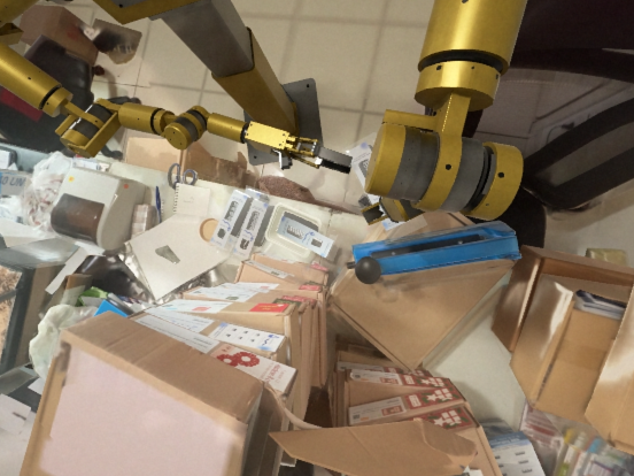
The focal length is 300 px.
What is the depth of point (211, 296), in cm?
53.7
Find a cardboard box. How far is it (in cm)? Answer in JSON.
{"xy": [321, 370], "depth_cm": 65.2}
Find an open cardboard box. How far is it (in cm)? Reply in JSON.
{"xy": [574, 323], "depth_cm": 56.0}
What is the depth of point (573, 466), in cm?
70.9
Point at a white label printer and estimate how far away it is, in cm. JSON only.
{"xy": [78, 206], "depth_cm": 90.4}
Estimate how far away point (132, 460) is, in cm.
27.2
